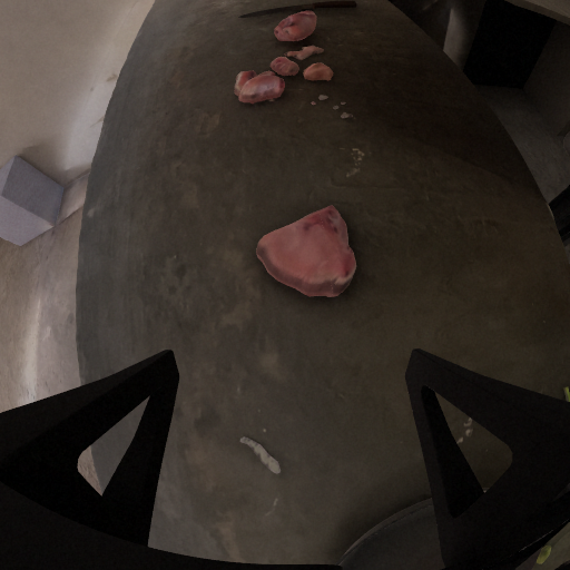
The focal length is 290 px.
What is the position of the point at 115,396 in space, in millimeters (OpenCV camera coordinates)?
(-43, 28, 60)

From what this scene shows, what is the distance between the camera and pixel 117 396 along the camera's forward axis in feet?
0.200

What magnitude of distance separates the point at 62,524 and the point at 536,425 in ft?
0.264

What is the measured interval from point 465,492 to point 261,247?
0.855 feet

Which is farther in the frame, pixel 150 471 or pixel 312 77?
pixel 312 77

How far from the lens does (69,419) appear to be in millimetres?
42

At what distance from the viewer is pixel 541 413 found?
39 millimetres

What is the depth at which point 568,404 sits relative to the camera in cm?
3.8

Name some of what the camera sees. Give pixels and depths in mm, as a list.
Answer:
- long meat chunk (256, 91): 354 mm

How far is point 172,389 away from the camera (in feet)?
0.312

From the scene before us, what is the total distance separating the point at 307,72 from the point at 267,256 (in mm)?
318

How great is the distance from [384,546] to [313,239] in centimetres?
34.2

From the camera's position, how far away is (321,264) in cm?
26.0

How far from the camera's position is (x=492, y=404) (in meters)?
0.052

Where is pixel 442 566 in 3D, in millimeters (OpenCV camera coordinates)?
(188, 335, 187)

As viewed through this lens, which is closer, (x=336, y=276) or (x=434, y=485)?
(x=434, y=485)

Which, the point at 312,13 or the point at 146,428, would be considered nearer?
the point at 146,428

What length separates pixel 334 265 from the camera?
0.850 ft
